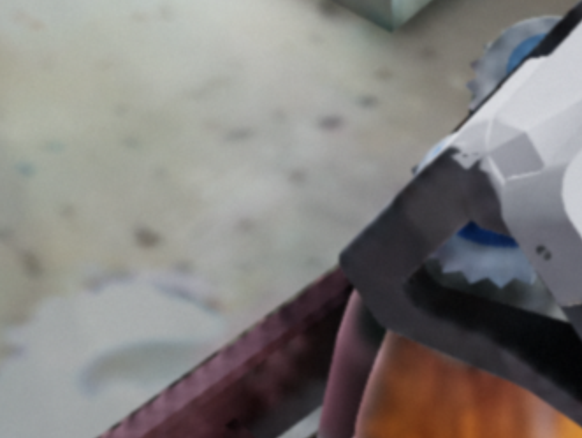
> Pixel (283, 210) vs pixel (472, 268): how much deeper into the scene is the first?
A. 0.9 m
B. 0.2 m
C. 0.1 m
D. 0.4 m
D
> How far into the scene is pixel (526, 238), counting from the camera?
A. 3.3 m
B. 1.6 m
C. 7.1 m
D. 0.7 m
D
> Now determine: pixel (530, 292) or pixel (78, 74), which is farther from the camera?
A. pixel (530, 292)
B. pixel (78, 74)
B
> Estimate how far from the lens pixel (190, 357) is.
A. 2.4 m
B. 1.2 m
B
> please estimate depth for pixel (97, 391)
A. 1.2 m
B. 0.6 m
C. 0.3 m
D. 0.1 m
A
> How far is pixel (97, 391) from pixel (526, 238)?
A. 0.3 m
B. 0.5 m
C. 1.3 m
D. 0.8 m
B
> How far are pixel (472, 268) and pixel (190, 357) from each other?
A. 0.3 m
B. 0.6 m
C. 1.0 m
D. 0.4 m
D
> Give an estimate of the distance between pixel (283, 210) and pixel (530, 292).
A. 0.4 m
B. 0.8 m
A
